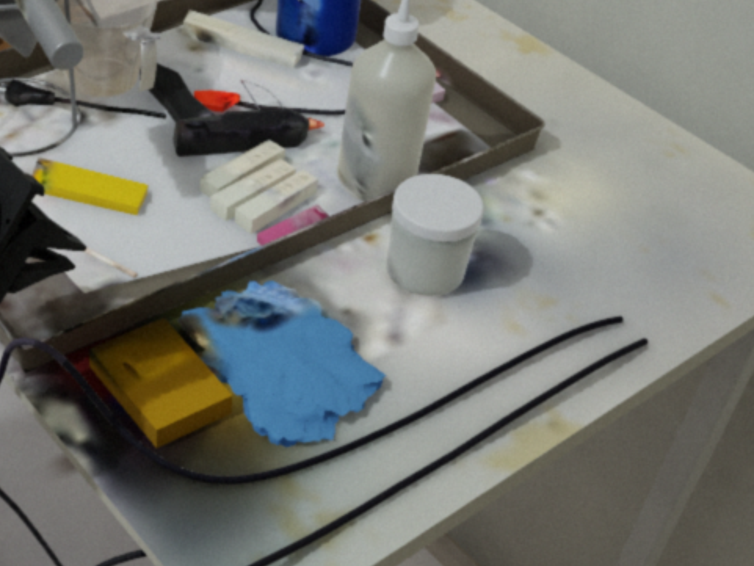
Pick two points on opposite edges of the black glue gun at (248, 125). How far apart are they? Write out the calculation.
Actual span ~ 15.3 cm
Edges: (164, 109), (307, 137)
Span in pixels = sqrt((307 - 164)**2 + (137 - 109)**2) = 146 px
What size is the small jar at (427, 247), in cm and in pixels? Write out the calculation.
Actual span ~ 10.8 cm
Edges: (416, 294), (445, 175)
Span in pixels = sqrt((445 - 416)**2 + (294 - 175)**2) = 122 px
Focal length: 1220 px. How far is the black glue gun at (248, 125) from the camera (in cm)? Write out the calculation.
Depth = focal length * actual span / span in pixels = 1220 * 15.3 / 146 = 127.8 cm
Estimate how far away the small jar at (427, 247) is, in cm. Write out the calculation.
Depth = focal length * actual span / span in pixels = 1220 * 10.8 / 122 = 108.0 cm
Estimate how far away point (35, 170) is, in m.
1.183
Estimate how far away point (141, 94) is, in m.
1.302
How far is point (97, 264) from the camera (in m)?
1.109
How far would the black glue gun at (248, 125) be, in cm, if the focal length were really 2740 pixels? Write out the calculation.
Depth = focal length * actual span / span in pixels = 2740 * 15.3 / 146 = 287.1 cm
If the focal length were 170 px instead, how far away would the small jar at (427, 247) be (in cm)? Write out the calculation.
Depth = focal length * actual span / span in pixels = 170 * 10.8 / 122 = 15.0 cm
